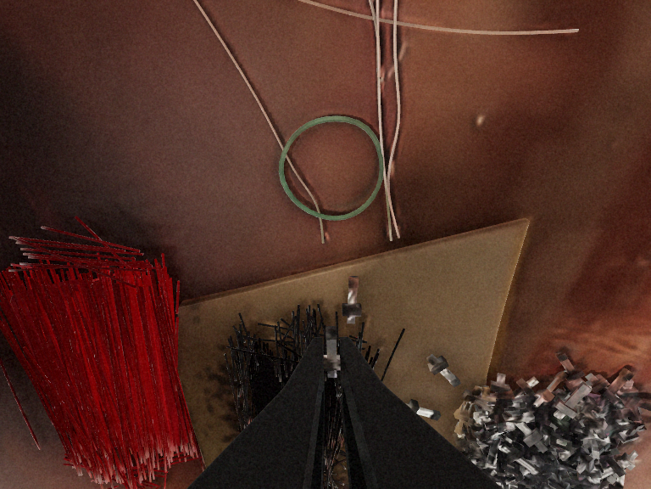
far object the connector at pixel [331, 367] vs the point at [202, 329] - the point at [202, 329]
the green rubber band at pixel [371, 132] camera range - 0.103 m
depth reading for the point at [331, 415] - 0.150 m
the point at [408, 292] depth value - 0.126 m
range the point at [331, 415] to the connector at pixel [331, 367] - 0.054 m
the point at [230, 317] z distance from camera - 0.130 m
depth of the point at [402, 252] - 0.118 m
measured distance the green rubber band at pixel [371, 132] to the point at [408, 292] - 0.060 m
